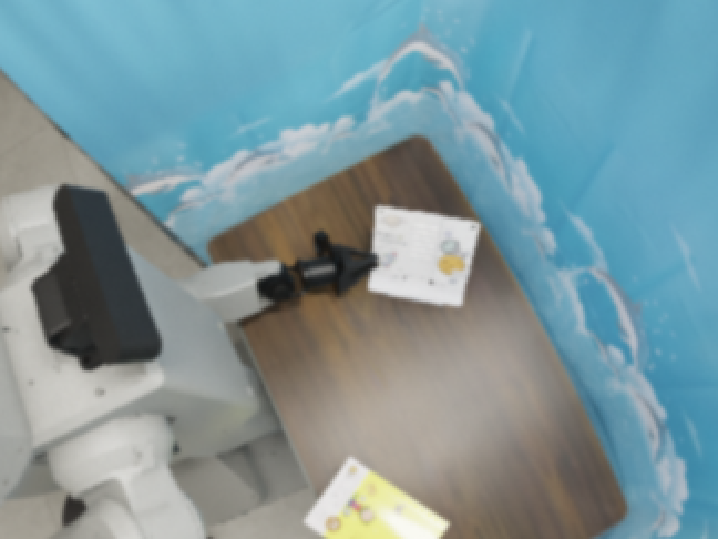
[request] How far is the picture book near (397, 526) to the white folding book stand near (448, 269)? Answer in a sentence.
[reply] That's roughly 0.54m.
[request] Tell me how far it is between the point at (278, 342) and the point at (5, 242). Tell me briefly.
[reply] ~0.69m
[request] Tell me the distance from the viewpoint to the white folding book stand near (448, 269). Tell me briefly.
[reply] Depth: 1.18m.
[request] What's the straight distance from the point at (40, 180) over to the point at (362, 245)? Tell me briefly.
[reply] Just about 1.78m.
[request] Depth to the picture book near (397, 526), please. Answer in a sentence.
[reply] It's 1.01m away.
